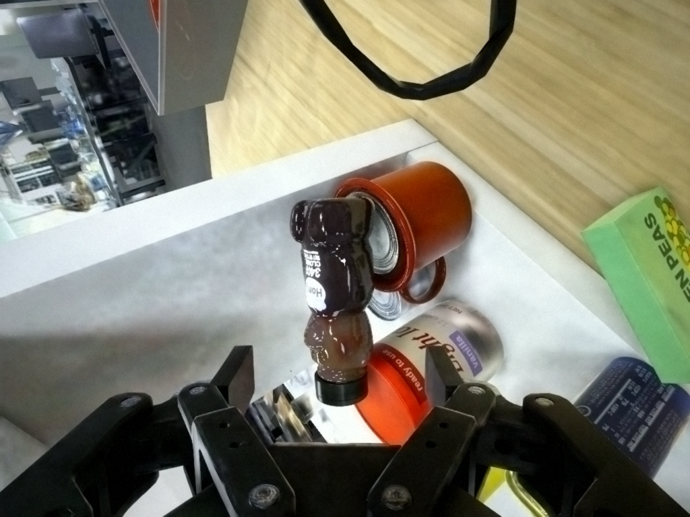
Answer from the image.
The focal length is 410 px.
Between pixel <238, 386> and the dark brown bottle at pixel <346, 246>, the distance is 13.8 cm.
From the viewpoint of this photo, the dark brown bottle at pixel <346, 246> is 26.9 cm away.
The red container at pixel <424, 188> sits 29.9 cm from the camera.
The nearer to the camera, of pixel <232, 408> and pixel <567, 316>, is pixel <232, 408>.
